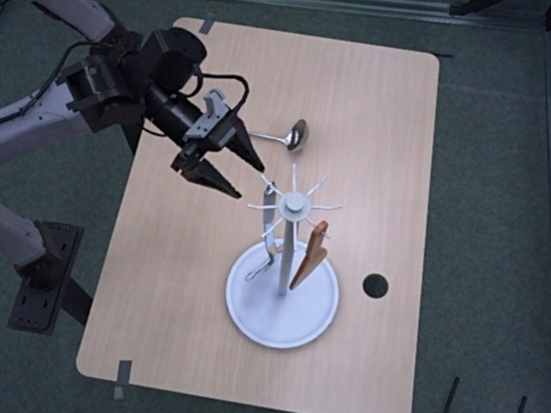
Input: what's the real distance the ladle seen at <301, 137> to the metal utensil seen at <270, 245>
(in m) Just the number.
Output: 0.35
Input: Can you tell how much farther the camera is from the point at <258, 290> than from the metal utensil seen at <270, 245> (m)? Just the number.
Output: 0.16
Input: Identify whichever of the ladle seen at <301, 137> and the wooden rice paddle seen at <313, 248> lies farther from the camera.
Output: ladle
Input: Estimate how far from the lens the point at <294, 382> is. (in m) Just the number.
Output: 1.11
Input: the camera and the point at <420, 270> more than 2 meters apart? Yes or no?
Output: No
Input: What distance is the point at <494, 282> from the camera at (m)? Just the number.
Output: 1.82
